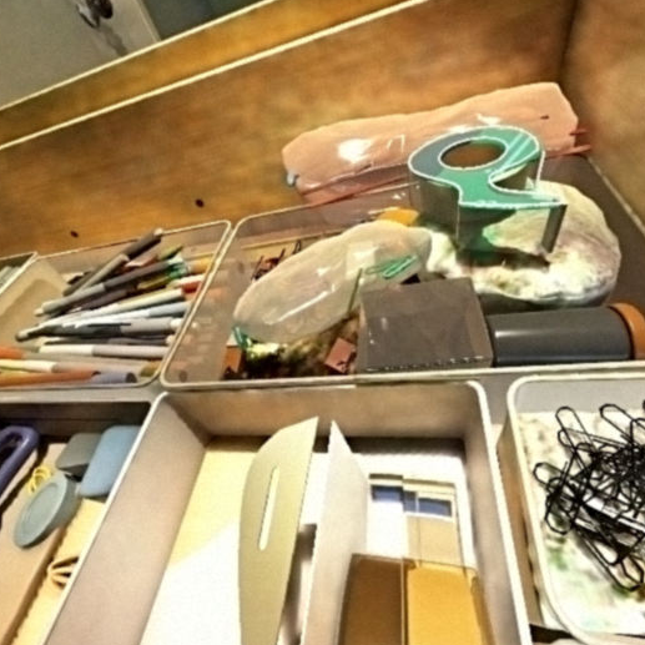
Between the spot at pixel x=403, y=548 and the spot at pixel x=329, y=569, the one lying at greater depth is the spot at pixel x=403, y=548.
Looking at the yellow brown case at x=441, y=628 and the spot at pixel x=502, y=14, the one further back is the spot at pixel x=502, y=14.
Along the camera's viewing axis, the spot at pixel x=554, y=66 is 0.21m out.
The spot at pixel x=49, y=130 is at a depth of 0.28m.
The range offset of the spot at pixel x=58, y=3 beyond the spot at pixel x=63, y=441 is 0.57m.
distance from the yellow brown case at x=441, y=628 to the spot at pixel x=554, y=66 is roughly 0.29m
